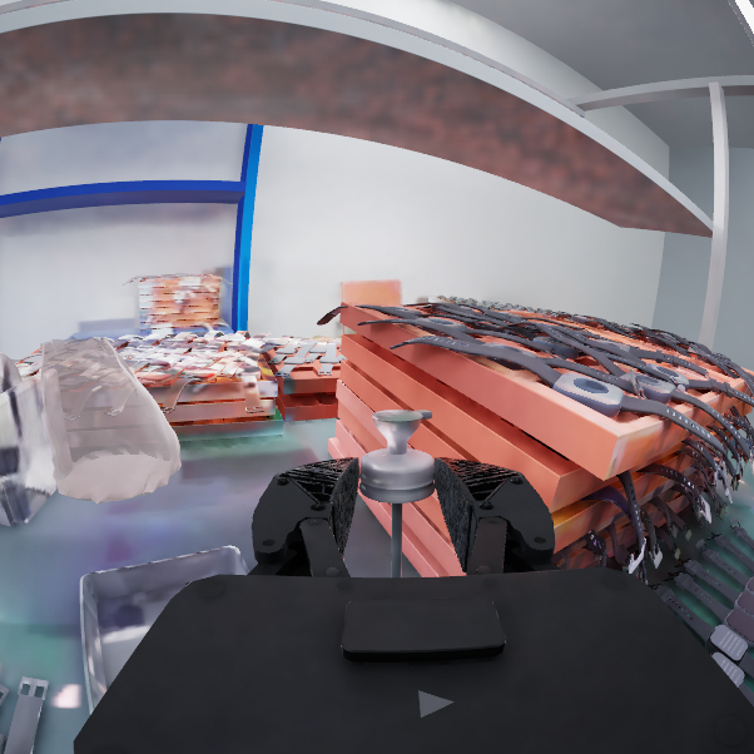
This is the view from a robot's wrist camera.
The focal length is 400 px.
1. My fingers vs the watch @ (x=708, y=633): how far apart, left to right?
right by 29.2 cm
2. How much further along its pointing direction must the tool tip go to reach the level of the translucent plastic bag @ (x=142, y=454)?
approx. 18.2 cm
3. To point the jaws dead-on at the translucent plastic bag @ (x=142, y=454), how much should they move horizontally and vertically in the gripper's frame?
left by 27.3 cm, down by 6.2 cm
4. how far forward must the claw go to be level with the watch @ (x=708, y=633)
approx. 1.2 cm
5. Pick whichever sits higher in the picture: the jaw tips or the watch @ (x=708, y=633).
the jaw tips
